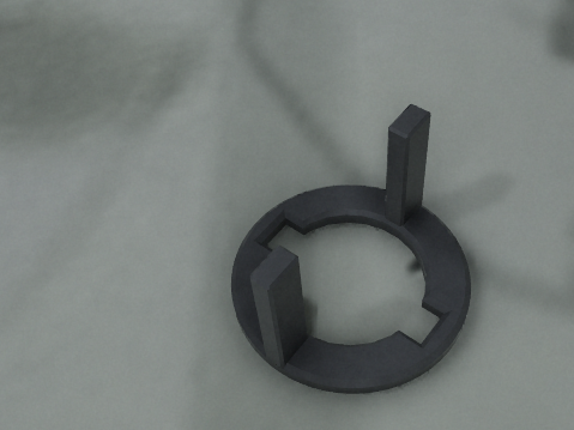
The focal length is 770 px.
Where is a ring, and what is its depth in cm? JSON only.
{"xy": [387, 367], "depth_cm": 15.0}
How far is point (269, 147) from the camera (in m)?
0.198
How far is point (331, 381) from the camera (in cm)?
15.1
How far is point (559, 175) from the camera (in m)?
0.181
